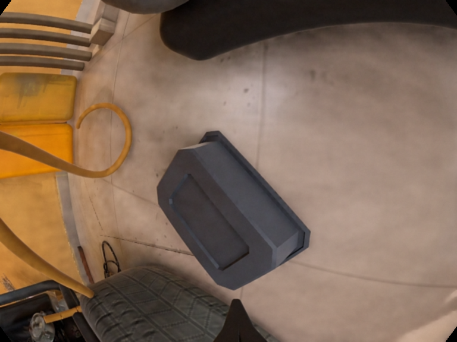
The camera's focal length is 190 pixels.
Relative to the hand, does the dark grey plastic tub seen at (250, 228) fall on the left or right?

right

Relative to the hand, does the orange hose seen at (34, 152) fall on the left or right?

left

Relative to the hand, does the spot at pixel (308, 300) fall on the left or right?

right

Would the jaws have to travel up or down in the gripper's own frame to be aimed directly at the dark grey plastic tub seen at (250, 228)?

up

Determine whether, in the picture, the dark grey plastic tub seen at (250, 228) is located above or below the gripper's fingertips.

above

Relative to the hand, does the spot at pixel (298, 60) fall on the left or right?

right

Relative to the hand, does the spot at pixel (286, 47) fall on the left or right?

right

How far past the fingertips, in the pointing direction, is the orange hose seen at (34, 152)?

around 43 millimetres

